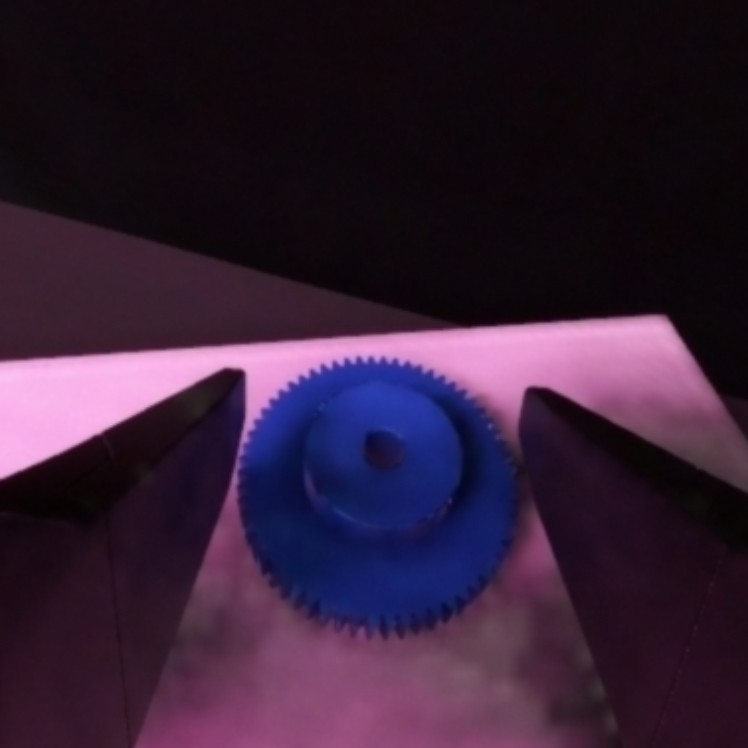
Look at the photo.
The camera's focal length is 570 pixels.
Operator: Looking at the large blue disc at (416, 531), how wide is it in mm? Use a full sentence.
Robot: The width of the large blue disc at (416, 531) is 60 mm.
